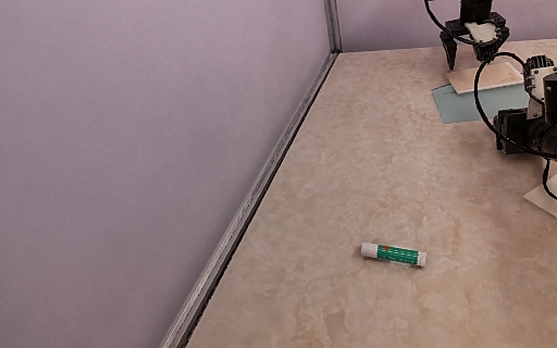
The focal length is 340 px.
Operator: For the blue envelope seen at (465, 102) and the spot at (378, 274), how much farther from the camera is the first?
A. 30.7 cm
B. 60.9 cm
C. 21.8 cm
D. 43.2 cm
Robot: C.
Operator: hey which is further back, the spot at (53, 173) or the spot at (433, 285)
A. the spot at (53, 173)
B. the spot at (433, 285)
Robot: B.
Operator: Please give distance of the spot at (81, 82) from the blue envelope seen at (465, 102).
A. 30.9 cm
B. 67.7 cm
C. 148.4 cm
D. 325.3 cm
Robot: B.
